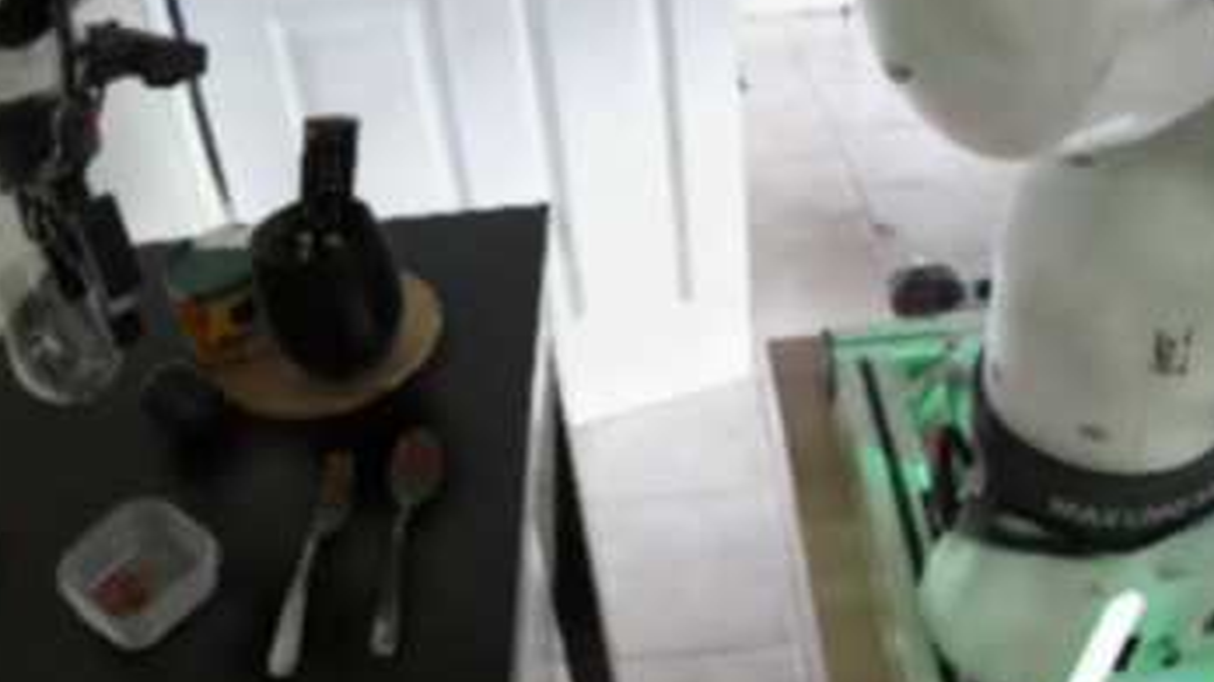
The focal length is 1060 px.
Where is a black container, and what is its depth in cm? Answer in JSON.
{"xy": [320, 337], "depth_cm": 67.2}
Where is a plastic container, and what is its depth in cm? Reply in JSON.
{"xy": [187, 540], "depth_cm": 58.3}
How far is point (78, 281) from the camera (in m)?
0.657
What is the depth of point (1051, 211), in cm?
36.3
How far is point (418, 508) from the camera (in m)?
0.620
